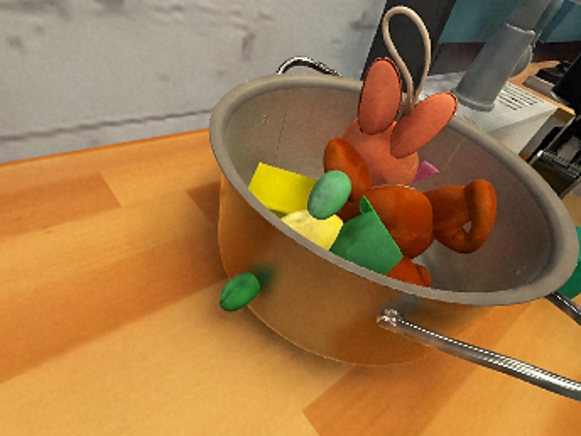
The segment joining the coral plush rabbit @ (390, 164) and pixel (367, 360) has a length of 3.0 in.
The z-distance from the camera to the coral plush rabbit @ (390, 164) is 5.4 in.
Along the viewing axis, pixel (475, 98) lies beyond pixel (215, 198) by 8.2 in.
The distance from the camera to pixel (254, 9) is 8.0 in.
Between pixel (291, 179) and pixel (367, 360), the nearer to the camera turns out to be pixel (367, 360).
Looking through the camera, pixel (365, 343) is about 4.0 in away.
